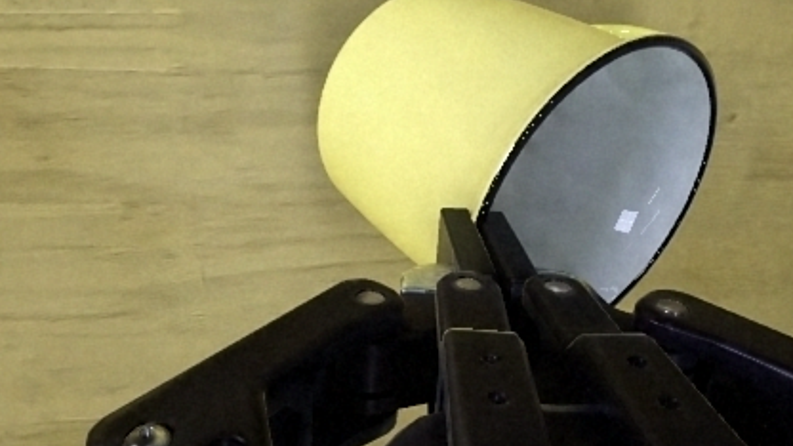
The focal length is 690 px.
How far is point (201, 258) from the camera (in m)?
0.277
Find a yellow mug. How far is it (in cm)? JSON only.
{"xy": [563, 141], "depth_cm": 24.4}
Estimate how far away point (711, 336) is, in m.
0.113
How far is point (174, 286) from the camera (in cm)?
28.0
